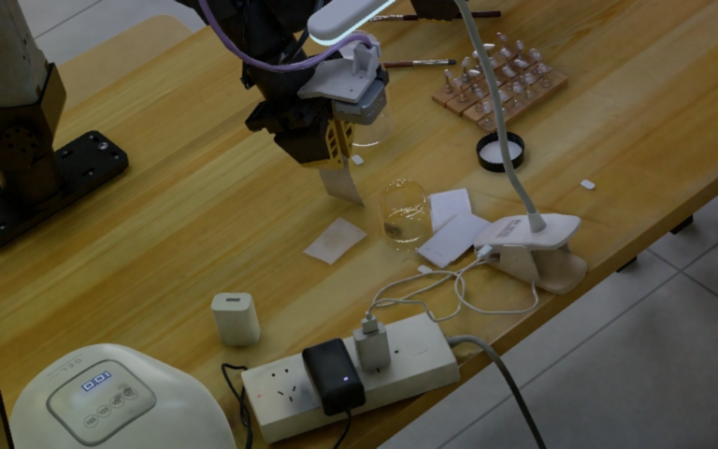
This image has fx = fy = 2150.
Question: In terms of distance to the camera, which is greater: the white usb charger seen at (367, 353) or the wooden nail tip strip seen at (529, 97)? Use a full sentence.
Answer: Out of the white usb charger seen at (367, 353) and the wooden nail tip strip seen at (529, 97), the one further from the camera is the wooden nail tip strip.

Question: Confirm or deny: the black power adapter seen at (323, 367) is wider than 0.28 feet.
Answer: No

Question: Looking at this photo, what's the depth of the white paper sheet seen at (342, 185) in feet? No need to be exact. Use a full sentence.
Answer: The white paper sheet seen at (342, 185) lies at roughly 7 feet from the camera.

